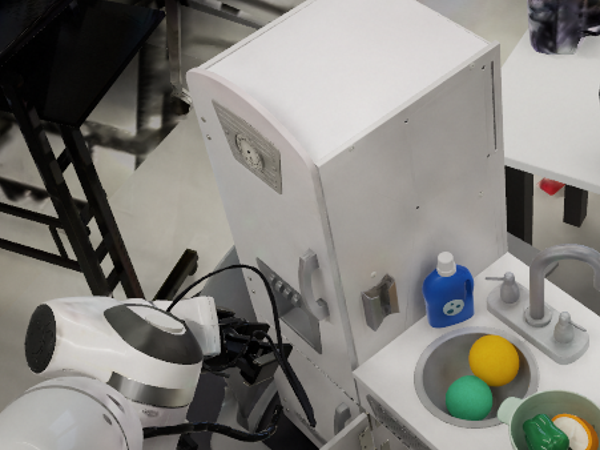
> Depth estimate for the yellow ball at column 494, row 352, please. Use m.
1.51 m
> whether the blue detergent bottle at column 459, row 290 is farther from the viewer than the point at column 67, row 163
Return a boolean.
false
> Looking at this photo, what's the depth of the tap knob at column 510, row 296? Use m.
1.55 m
> I'd like the distance from the camera to the tap spout at column 535, row 301. Use m.
1.50 m
> Which is at less depth: the point at column 71, row 12 or the point at column 406, row 195?
the point at column 406, row 195
> Depth comparison between the point at column 131, row 41 and the point at column 354, row 181: which is farther?
the point at column 131, row 41
> Say the depth of the point at column 57, row 1. Use m.
2.14 m
